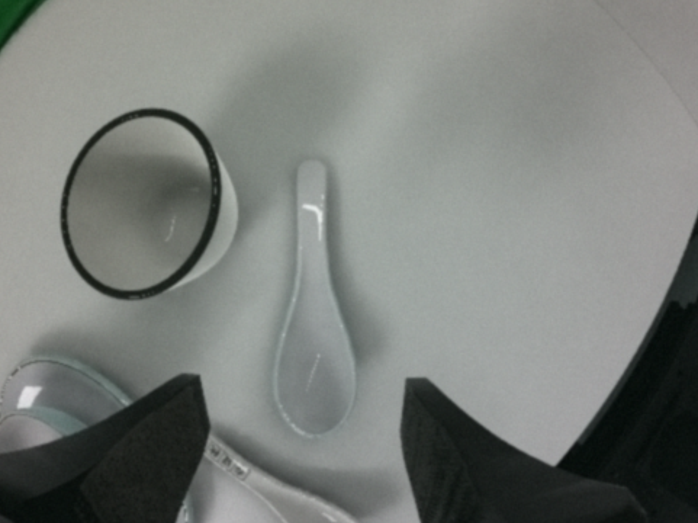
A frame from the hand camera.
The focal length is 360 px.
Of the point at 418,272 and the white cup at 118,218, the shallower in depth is the white cup at 118,218.
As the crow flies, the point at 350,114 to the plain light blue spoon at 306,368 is 144 millimetres.
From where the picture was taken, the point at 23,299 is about 186 millimetres away.
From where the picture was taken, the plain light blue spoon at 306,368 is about 185 millimetres away.
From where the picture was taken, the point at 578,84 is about 204 millimetres away.
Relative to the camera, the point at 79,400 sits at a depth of 180 millimetres.
